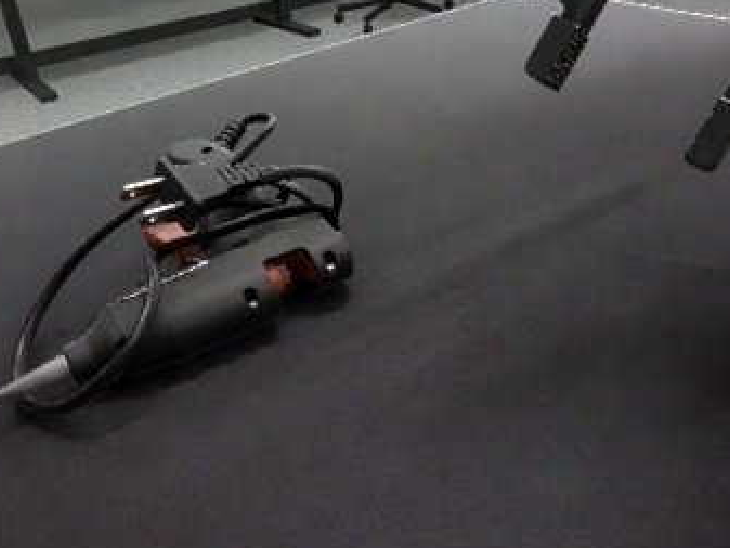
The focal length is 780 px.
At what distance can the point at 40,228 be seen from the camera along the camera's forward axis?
0.38 meters

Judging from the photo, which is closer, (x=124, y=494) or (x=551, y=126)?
(x=124, y=494)

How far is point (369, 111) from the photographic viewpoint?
469 millimetres

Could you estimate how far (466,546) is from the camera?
19.0 cm

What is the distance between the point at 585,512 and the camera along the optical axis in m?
0.20

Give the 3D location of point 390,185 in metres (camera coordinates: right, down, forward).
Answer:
(0.013, -0.043, 0.376)

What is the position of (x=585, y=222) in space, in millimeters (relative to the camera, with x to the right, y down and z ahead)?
(92, -22, 322)

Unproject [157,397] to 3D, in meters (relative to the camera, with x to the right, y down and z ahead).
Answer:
(-0.067, 0.039, 0.256)

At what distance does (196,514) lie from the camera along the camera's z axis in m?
0.21

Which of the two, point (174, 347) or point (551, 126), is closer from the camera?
point (174, 347)

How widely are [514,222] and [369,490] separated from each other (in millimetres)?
156

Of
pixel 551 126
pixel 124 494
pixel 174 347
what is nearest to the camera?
pixel 124 494

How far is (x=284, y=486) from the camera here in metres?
0.21

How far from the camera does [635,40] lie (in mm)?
538

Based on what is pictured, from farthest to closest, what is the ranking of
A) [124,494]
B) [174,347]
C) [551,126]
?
[551,126]
[174,347]
[124,494]

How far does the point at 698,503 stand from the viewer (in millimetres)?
193

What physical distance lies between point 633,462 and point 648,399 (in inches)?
1.04

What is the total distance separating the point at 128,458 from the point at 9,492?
33 mm

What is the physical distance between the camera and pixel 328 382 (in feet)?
0.82

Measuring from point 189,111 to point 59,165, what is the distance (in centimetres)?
9.4

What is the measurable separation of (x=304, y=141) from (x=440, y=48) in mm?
182

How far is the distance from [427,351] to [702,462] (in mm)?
90
